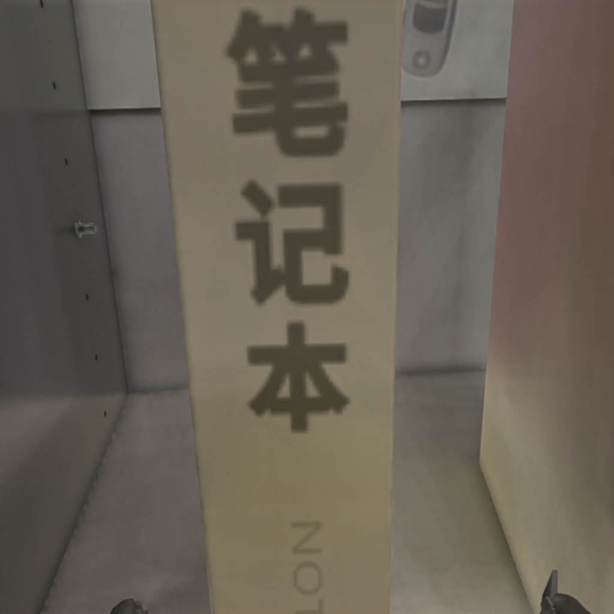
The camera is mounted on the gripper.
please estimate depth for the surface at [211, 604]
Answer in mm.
101 mm

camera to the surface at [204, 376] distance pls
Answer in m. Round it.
0.09 m

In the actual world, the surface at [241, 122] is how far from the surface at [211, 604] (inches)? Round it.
3 in

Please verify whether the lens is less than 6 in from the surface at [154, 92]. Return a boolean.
false

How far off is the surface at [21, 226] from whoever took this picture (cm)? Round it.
21 cm

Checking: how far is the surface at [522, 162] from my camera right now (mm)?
203 mm

